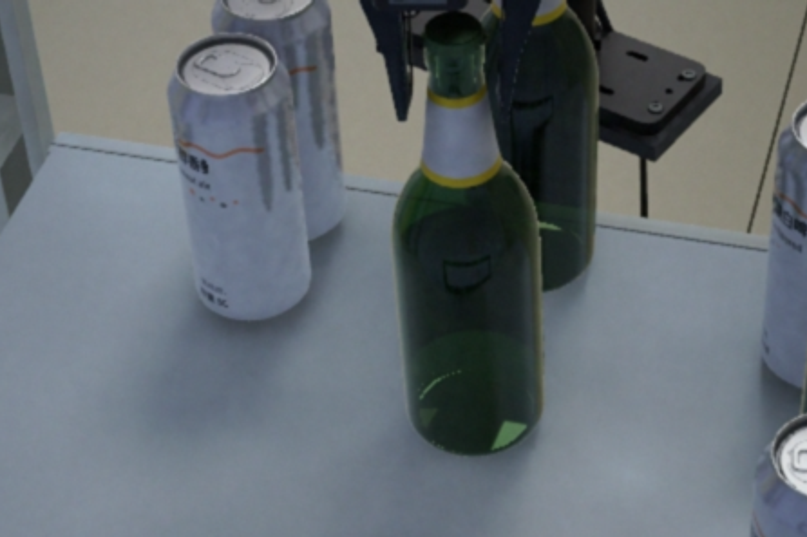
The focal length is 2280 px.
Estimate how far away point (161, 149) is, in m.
1.422
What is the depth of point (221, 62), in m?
1.213
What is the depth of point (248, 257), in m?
1.260
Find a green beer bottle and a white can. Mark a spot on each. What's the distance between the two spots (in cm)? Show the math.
Green beer bottle: at (453, 257), depth ≈ 111.4 cm
White can: at (232, 129), depth ≈ 119.6 cm
Offset in the image plane ≈ 13.4 cm
Depth offset = 119.6 − 111.4 = 8.2 cm
Straight-line distance = √(offset in the image plane² + depth offset²) = √(13.4² + 8.2²) = 15.7 cm
